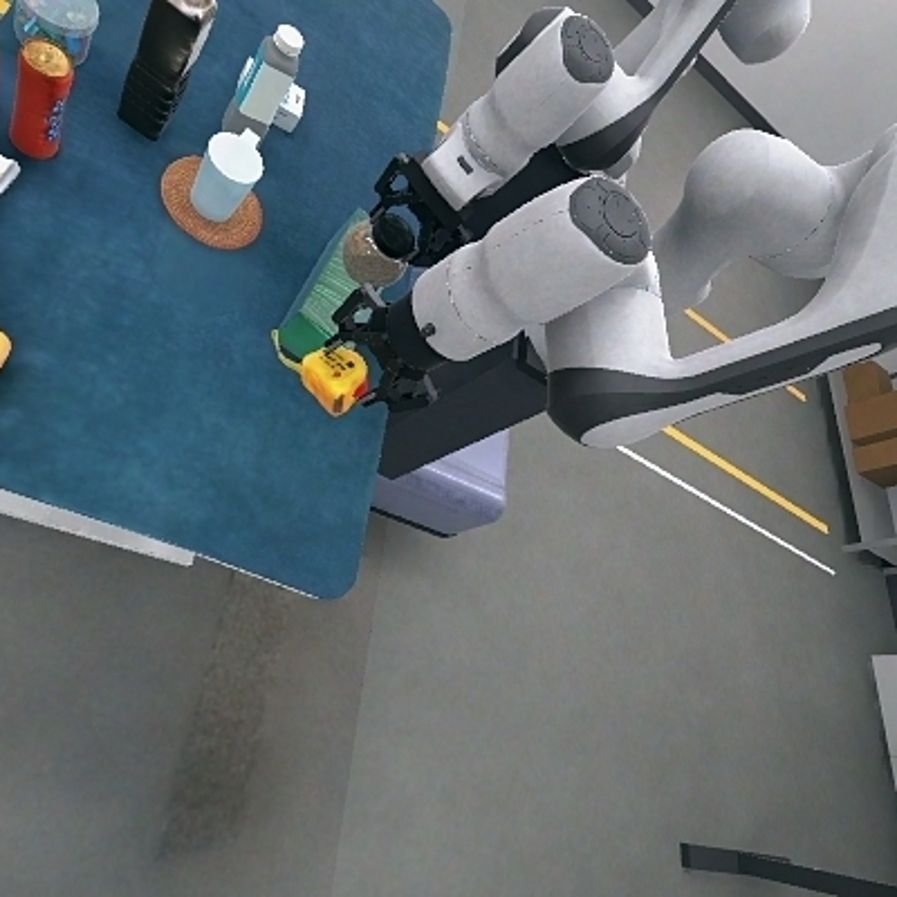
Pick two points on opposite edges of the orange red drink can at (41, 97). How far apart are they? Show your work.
Physical size ≈ 14.2 cm
Edge pixels: (34, 156), (48, 40)
Size in the image = √((48 - 34)² + (156 - 40)²) = 117 px
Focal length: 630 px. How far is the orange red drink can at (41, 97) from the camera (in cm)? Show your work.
Depth = focal length · physical size / size in the image = 630 · 14.2 / 117 = 76.5 cm
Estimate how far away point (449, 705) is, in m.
1.776
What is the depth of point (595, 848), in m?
1.901
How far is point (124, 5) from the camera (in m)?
0.987
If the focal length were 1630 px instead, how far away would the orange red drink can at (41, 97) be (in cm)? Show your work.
Depth = focal length · physical size / size in the image = 1630 · 14.2 / 117 = 197.8 cm
